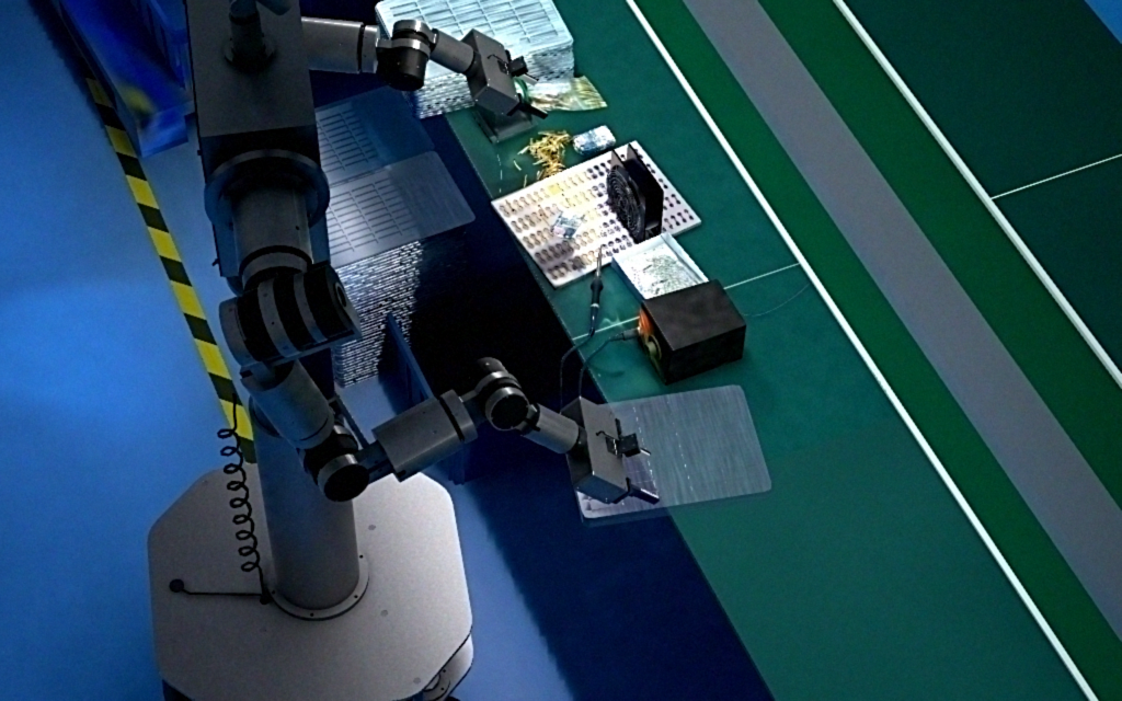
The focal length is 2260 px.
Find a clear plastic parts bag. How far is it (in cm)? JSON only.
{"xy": [550, 96], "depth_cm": 448.9}
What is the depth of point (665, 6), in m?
4.69
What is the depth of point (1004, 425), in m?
2.79
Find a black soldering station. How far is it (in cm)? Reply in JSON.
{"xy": [690, 348], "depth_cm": 400.6}
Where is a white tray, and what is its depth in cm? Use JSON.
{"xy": [640, 251], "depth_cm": 425.0}
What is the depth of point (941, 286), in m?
2.93
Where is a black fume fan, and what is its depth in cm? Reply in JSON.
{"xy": [642, 198], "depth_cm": 416.5}
